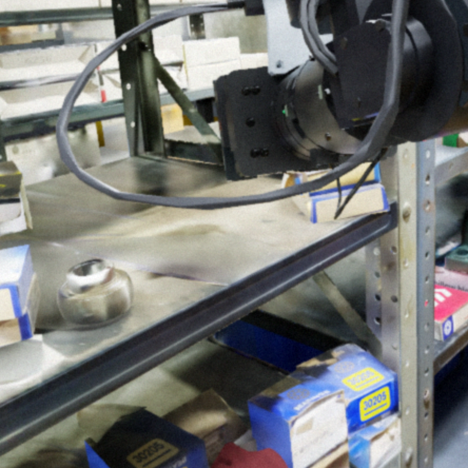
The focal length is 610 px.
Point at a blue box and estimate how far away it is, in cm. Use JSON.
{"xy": [304, 427], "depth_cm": 54.1}
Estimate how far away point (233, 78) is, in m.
0.371
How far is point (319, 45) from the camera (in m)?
0.245
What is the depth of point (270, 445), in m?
0.566
